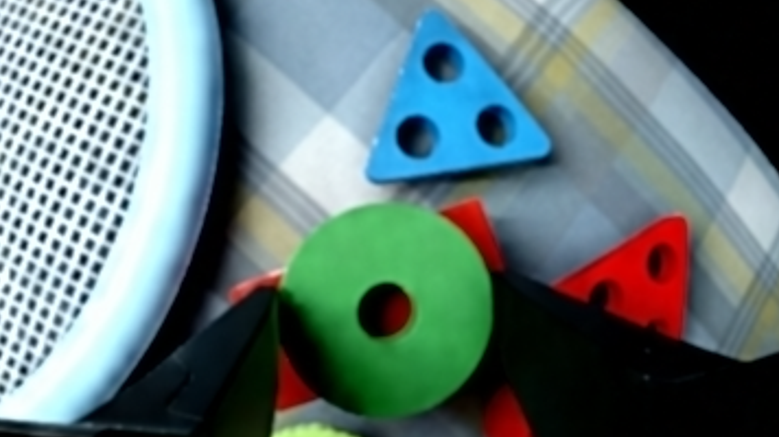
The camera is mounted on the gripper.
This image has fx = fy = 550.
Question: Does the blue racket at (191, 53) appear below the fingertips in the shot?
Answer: No

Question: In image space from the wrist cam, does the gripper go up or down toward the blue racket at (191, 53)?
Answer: Up

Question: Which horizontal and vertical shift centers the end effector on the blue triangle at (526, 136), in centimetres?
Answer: 4.4 centimetres right / 2.5 centimetres up

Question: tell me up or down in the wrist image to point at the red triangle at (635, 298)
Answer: Down

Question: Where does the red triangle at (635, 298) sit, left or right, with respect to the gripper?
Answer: Right

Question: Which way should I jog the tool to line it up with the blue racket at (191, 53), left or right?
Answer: Left

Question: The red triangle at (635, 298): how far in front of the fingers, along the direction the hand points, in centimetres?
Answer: 2.1 centimetres

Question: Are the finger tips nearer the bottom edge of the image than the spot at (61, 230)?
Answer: Yes

